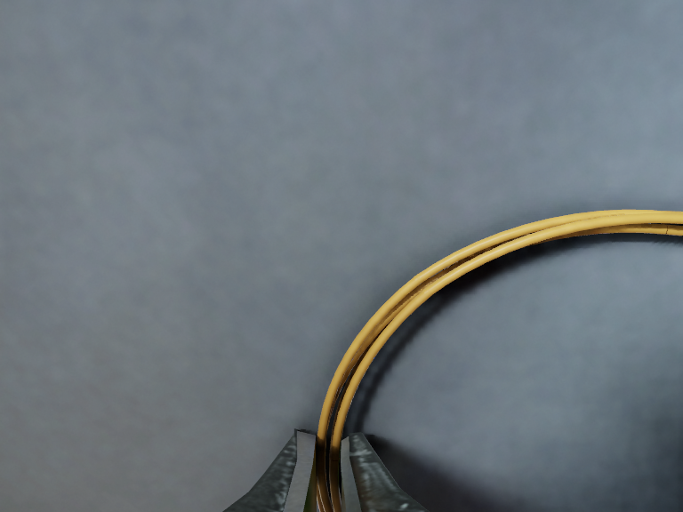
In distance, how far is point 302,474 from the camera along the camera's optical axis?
0.109 metres

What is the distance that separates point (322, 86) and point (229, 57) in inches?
0.63

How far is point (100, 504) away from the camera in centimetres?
15.8

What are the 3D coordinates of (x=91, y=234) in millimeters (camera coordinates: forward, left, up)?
(125, 47, 4)

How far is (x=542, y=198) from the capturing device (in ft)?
0.398

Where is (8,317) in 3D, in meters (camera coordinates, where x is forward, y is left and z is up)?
(0.134, 0.067, -0.012)

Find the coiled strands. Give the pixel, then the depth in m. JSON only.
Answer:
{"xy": [501, 242], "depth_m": 0.119}

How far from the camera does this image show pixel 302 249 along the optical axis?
0.411 ft

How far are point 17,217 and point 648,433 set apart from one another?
13.7 cm

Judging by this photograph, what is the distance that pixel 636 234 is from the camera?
124 millimetres

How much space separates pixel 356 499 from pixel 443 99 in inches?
2.60

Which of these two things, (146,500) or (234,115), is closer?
(234,115)

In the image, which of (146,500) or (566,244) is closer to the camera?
(566,244)

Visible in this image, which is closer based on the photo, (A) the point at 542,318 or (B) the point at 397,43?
(B) the point at 397,43

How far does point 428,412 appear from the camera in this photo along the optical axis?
14.3 cm

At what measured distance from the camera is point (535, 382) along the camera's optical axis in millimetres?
139

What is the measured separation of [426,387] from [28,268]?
8.3 cm

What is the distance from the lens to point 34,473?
154mm
